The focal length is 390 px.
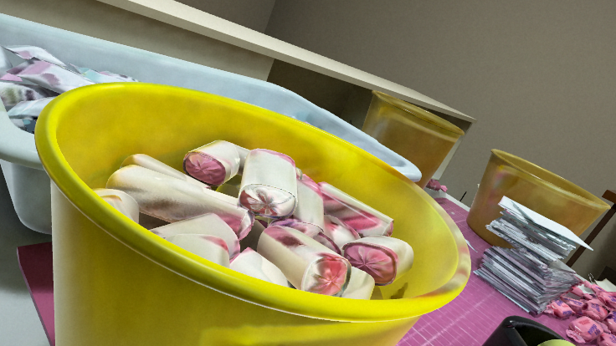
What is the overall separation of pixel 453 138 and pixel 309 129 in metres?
0.412

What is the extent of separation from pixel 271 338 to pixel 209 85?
1.546ft

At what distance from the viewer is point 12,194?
22.2 centimetres

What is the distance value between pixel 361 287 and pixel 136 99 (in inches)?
4.94

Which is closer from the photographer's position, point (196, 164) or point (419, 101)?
point (196, 164)

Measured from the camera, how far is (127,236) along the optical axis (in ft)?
0.267

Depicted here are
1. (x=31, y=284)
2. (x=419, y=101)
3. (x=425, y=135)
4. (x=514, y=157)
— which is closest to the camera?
(x=31, y=284)

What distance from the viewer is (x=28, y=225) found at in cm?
22.4

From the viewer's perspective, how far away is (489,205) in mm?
540

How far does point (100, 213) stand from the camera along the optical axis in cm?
8.4

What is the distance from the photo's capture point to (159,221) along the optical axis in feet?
0.542

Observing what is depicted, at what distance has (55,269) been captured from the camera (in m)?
0.118

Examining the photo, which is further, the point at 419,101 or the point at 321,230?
the point at 419,101

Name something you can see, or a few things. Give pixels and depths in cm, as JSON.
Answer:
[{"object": "sleeved candy", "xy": [210, 167], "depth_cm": 18.4}, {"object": "pink candy", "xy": [558, 307], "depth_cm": 41.4}]

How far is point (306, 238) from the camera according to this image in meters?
0.147

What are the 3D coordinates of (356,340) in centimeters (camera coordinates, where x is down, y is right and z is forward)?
(4.3, 1.3, 10.1)

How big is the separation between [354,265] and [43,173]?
0.541 feet

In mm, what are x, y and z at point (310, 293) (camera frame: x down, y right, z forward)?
(26, 1, 86)
